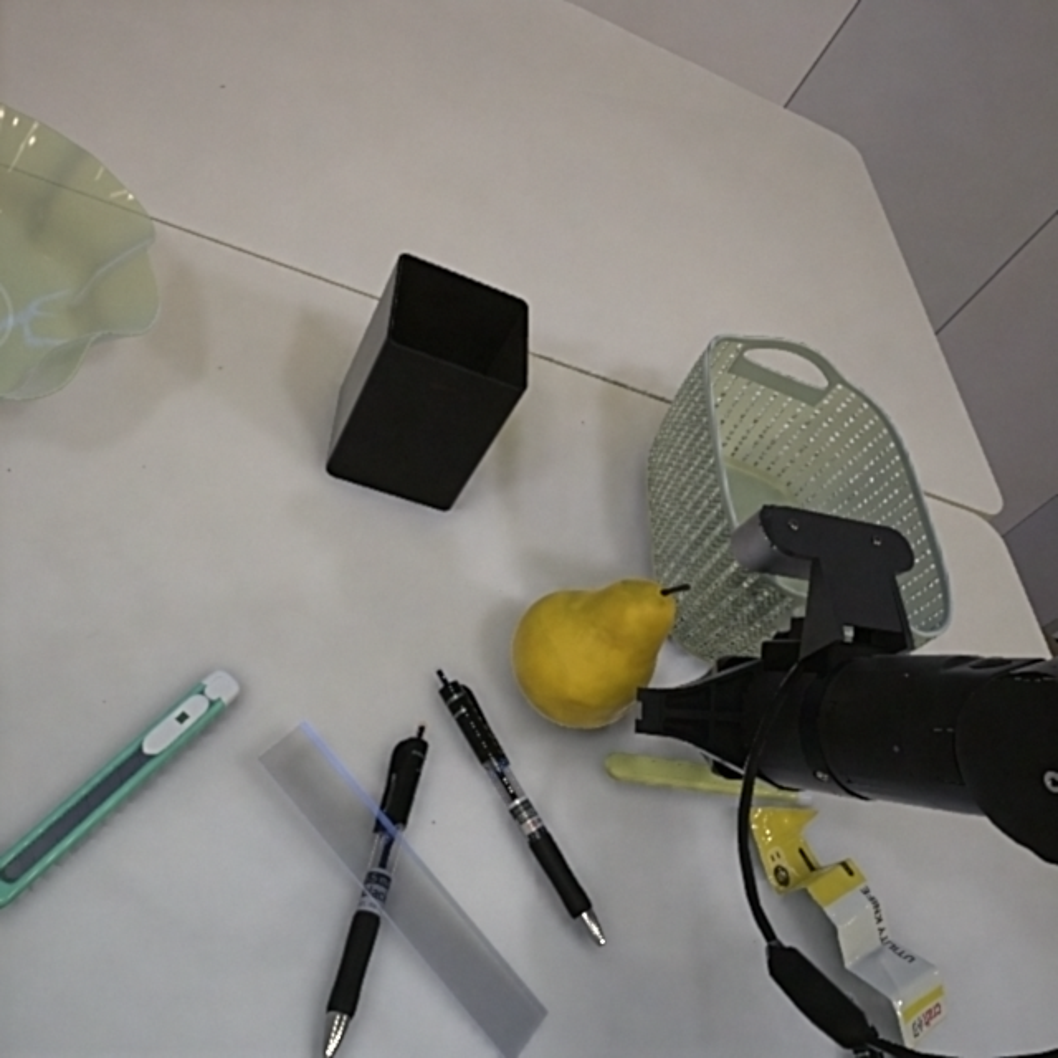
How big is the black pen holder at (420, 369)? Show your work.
Real span ≈ 12.5 cm
Edge pixels: (390, 495), (476, 281)
Span in pixels = √((476 − 390)² + (495 − 281)²) = 231 px
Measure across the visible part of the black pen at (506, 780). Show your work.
Real span ≈ 14.8 cm
Edge pixels: (438, 664), (603, 944)
Span in pixels = √((603 − 438)² + (944 − 664)²) = 325 px
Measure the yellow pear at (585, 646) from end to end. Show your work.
Real span ≈ 7.4 cm
Edge pixels: (553, 721), (614, 582)
Span in pixels = √((614 − 553)² + (721 − 582)²) = 152 px
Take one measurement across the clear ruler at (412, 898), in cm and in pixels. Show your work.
Real span ≈ 15.9 cm
Edge pixels: (280, 739), (529, 1039)
Span in pixels = √((529 − 280)² + (1039 − 739)²) = 390 px
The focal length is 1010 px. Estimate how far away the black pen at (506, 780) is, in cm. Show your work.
Depth = focal length × real span / span in pixels = 1010 × 14.8 / 325 = 46.0 cm
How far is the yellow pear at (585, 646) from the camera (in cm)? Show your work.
Depth = focal length × real span / span in pixels = 1010 × 7.4 / 152 = 49.2 cm
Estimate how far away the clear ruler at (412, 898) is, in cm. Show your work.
Depth = focal length × real span / span in pixels = 1010 × 15.9 / 390 = 41.2 cm
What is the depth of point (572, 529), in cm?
60.8
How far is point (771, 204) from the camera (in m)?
1.015
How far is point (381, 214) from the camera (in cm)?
71.5
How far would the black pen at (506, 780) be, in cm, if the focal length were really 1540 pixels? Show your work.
Depth = focal length × real span / span in pixels = 1540 × 14.8 / 325 = 70.1 cm
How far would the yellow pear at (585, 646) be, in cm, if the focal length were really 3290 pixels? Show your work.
Depth = focal length × real span / span in pixels = 3290 × 7.4 / 152 = 160.2 cm
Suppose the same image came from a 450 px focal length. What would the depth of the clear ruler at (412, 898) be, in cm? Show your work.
Depth = focal length × real span / span in pixels = 450 × 15.9 / 390 = 18.3 cm
